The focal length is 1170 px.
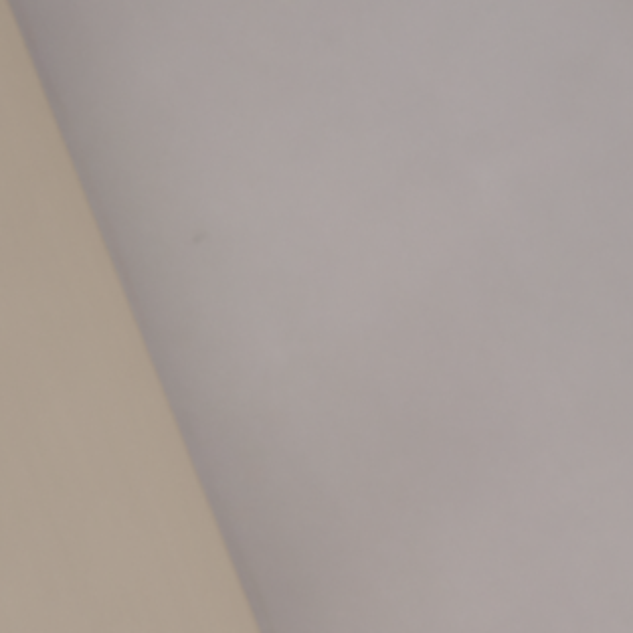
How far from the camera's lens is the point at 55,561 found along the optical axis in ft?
1.30

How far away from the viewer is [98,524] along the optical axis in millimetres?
427

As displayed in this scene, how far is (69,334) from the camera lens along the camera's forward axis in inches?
18.12

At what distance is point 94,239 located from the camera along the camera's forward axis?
50.7cm

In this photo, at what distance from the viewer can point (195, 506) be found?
49.2cm

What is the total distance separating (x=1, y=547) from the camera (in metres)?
0.38

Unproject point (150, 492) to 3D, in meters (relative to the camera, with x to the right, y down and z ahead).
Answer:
(-0.067, 0.070, 0.467)

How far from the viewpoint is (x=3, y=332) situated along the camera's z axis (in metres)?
0.42

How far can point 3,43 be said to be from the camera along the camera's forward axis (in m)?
0.51

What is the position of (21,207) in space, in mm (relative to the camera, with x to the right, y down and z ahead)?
(-120, -44, 466)

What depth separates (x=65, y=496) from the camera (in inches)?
16.41

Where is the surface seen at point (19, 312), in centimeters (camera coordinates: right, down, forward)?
(-11.3, -0.1, 43.6)
